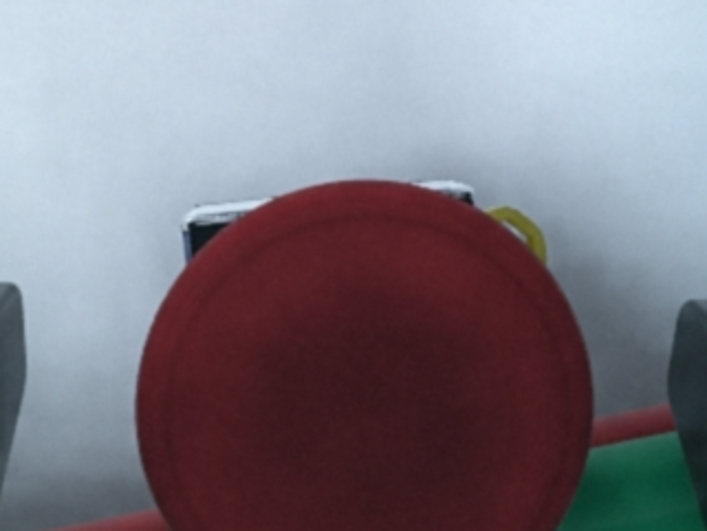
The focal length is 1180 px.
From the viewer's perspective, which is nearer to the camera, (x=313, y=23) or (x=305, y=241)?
(x=305, y=241)

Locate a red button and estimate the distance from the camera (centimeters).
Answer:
(439, 435), 9.4 centimeters

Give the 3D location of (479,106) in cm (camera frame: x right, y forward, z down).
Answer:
(1.8, 16.7, -2.3)

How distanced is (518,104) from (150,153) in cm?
5.3

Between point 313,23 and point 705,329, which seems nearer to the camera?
point 705,329

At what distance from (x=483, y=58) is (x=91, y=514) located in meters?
0.086

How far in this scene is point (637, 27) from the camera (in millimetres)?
167

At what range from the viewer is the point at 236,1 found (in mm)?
164

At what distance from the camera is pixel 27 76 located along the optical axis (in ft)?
0.536

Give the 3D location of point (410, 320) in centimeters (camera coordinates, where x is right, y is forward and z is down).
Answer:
(0.4, 9.3, 0.4)

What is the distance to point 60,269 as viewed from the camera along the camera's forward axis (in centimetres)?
16.7

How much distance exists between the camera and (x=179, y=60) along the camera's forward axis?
0.164 m

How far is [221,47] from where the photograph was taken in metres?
0.165

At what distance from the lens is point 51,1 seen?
0.162m

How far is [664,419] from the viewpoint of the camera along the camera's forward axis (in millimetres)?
141

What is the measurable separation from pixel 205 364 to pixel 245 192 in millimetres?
76

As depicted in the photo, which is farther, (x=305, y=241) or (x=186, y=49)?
(x=186, y=49)

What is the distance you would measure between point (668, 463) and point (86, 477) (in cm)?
8.4
